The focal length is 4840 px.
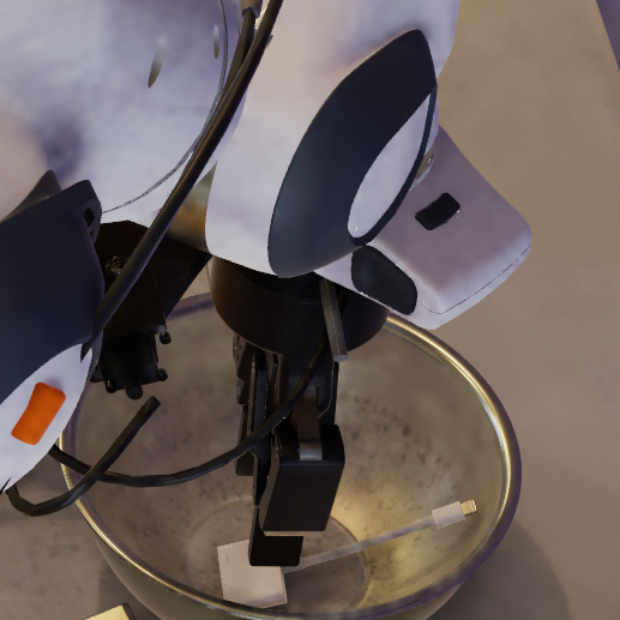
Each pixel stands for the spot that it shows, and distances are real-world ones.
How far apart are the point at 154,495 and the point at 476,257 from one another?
11.10 inches

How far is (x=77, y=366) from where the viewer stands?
1422 mm

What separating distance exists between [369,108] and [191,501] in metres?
0.39

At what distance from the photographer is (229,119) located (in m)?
1.46

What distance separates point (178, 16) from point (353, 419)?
0.66 m

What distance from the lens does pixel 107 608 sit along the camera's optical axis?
6.847 feet

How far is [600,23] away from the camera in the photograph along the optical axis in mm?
2399

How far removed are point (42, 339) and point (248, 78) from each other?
0.12 m

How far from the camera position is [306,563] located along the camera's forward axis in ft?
6.86

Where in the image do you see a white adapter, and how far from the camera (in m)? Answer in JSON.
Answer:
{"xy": [235, 575], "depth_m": 2.091}

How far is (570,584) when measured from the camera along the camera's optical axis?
2.13 meters

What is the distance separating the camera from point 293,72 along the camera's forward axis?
177.3 cm

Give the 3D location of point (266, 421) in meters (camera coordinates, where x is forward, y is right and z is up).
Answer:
(1.898, -0.017, -0.044)

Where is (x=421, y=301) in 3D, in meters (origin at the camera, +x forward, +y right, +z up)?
(1.884, 0.043, 0.003)

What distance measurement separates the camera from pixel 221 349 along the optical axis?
213.5 centimetres
